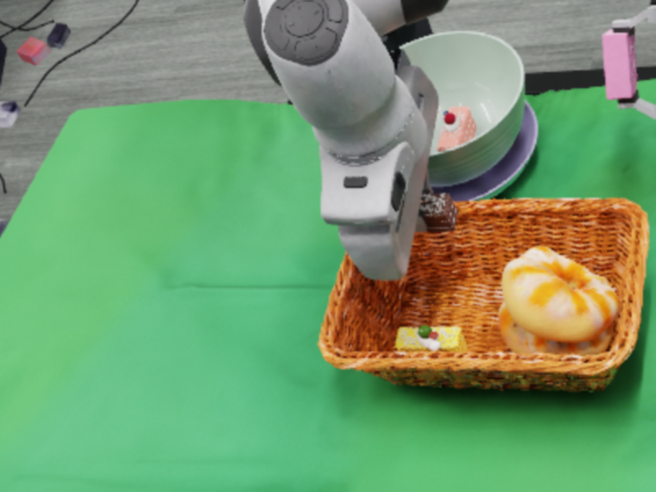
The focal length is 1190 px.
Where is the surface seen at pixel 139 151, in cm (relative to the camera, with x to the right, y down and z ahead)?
(-25.2, -12.7, 158.6)

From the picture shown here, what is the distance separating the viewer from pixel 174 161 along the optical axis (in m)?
1.546

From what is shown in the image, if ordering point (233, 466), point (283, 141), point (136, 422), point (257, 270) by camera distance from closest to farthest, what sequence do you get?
point (233, 466), point (136, 422), point (257, 270), point (283, 141)

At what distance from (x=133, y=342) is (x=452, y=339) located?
1.304 feet

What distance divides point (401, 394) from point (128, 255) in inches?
17.35

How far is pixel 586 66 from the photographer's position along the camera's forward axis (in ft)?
8.061

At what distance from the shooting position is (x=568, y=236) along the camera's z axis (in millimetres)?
1159

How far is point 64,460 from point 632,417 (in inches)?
23.20

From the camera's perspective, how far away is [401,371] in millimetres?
1124

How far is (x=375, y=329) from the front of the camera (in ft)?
3.917

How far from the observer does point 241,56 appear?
114.20 inches

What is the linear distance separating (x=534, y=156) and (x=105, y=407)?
0.548 metres

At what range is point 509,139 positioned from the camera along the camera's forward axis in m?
1.268

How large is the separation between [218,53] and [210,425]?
6.049ft

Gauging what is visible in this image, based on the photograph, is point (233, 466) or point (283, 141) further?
point (283, 141)

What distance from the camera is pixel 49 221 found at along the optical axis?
1.550m

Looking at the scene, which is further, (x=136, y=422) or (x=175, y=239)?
(x=175, y=239)

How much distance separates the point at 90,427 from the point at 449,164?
0.476 metres

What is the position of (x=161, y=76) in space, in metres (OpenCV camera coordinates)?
(-0.417, -0.426, 2.962)

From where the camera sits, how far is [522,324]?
1082 mm

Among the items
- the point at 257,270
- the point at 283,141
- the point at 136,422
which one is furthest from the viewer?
the point at 283,141

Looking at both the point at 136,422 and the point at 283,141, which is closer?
the point at 136,422

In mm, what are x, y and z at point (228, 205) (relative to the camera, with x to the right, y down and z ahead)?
(-122, -50, 1451)
